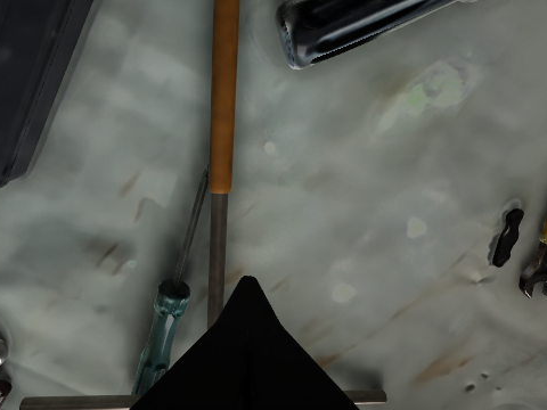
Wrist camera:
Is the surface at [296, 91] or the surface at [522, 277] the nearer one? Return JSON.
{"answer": "surface at [296, 91]"}

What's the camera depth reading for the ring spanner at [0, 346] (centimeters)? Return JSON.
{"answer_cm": 17.9}

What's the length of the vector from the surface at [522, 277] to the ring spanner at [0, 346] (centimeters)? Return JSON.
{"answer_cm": 28.5}

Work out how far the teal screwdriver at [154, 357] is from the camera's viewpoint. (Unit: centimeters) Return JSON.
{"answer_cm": 17.3}

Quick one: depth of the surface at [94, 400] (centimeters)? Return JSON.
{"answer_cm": 16.7}

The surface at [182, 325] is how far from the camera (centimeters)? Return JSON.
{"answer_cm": 18.8}

